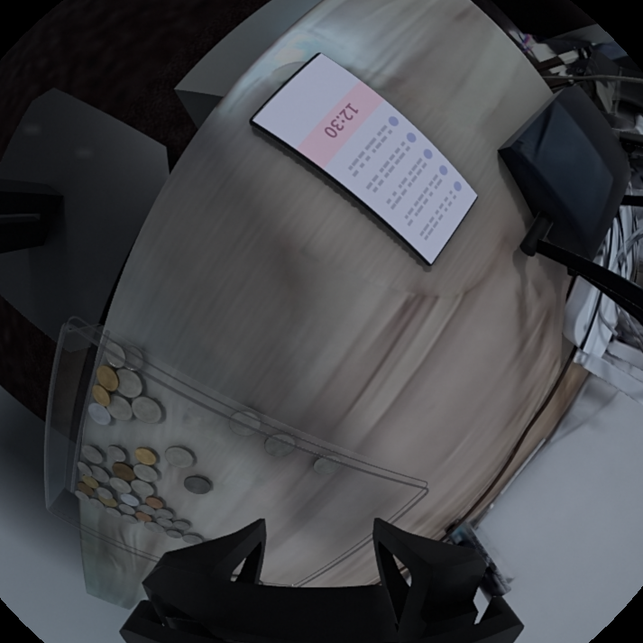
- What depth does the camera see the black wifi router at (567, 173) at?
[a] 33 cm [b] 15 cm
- [b] 15 cm
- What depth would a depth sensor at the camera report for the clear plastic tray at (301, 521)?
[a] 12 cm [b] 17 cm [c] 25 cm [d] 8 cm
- [c] 25 cm
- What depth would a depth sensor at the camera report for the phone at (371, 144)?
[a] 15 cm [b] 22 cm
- [a] 15 cm
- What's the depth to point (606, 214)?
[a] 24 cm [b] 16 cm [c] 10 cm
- [b] 16 cm
